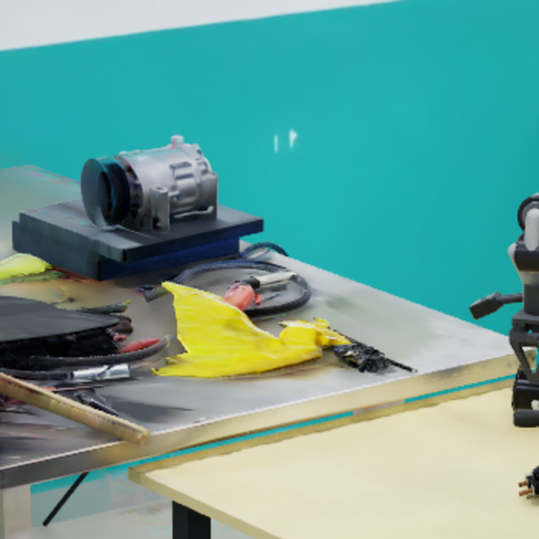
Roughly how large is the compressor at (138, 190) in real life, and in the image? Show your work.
Actual size ~ 22.9 cm
Edge pixels: (84, 203), (216, 173)
Apparent size = sqrt((216 - 84)**2 + (203 - 173)**2) = 135 px
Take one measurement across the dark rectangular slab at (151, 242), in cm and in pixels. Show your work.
Actual size ~ 39.2 cm
Edge pixels: (12, 236), (239, 246)
Apparent size = sqrt((239 - 12)**2 + (246 - 236)**2) = 227 px
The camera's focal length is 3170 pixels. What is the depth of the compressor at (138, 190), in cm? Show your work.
Depth = focal length * actual size / apparent size = 3170 * 22.9 / 135 = 537.7 cm
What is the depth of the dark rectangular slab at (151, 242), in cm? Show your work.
Depth = focal length * actual size / apparent size = 3170 * 39.2 / 227 = 547.4 cm
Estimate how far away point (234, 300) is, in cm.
506.7
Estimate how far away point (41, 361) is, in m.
4.781
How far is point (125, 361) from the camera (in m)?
4.814
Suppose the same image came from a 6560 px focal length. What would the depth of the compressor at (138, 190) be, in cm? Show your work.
Depth = focal length * actual size / apparent size = 6560 * 22.9 / 135 = 1112.8 cm
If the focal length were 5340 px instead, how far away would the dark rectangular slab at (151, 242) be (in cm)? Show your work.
Depth = focal length * actual size / apparent size = 5340 * 39.2 / 227 = 922.1 cm
